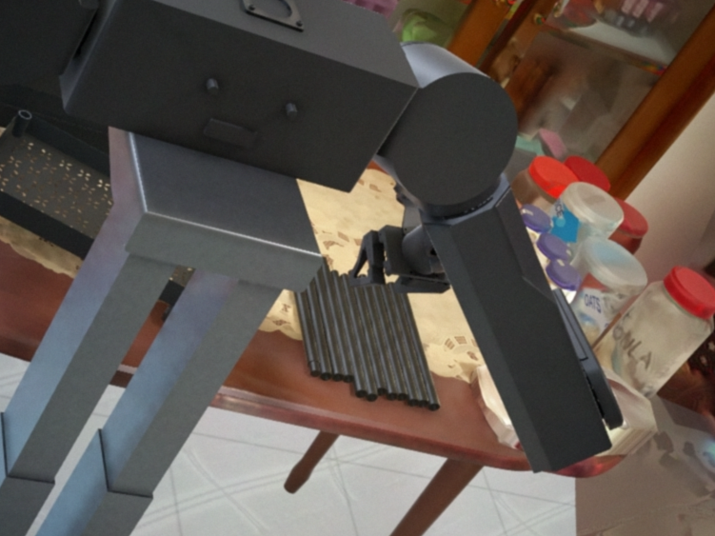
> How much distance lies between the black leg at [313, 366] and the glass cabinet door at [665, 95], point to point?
About 1.03 m, straight-line.
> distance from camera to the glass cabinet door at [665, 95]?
Its depth is about 2.55 m.
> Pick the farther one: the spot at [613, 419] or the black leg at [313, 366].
The black leg at [313, 366] is further away.
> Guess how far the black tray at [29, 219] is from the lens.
About 1.73 m.
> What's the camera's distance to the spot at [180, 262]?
Estimated at 1.07 m.
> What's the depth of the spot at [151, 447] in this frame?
The depth is 1.22 m.
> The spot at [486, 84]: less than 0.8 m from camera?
Nope
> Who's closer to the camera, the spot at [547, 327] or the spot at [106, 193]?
The spot at [547, 327] is closer to the camera.
